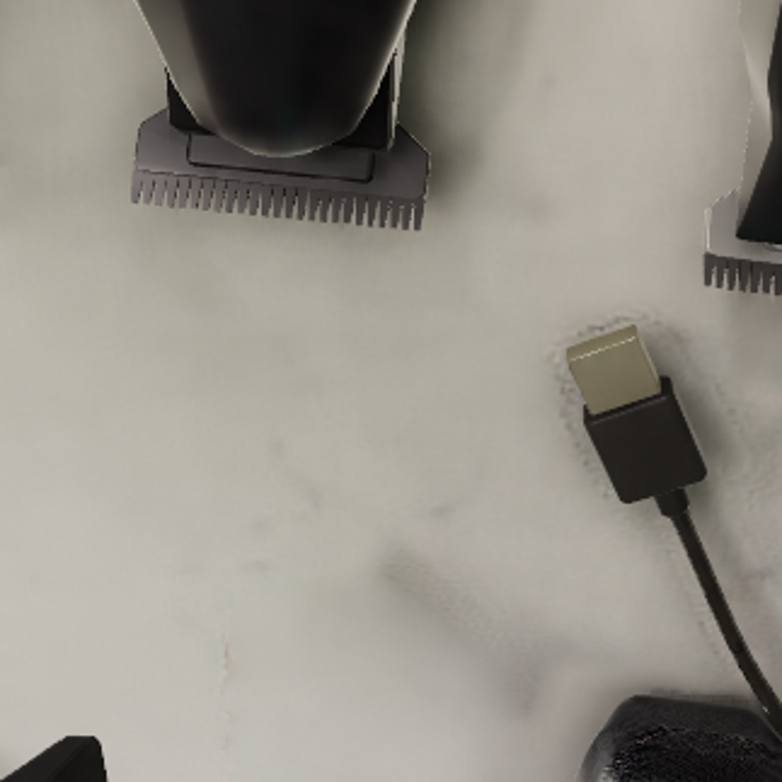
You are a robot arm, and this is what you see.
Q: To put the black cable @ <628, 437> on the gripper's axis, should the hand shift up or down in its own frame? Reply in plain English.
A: For pointing at the black cable @ <628, 437>, the required vertical shift in the end effector's frame is down.
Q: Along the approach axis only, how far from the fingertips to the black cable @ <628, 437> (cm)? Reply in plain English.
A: The approach-axis offset between the TCP and the black cable @ <628, 437> is 8.7 centimeters.
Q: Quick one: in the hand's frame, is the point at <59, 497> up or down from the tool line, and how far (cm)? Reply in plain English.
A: For the arm to point straight at the point at <59, 497>, its up/down shift in the tool frame is 3.2 centimeters down.
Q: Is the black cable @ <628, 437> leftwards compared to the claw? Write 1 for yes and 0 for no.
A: 0
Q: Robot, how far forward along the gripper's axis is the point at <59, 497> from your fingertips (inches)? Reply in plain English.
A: The along-axis distance from the fingertips to the point at <59, 497> works out to 3.8 inches.
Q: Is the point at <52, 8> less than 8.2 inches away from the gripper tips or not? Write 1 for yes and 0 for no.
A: 1
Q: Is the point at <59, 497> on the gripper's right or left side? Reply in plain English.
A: The point at <59, 497> is positioned to the gripper's left.
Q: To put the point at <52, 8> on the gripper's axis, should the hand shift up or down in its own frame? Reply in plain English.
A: To aim directly at the point at <52, 8>, the end effector must shift, in its own frame, up.
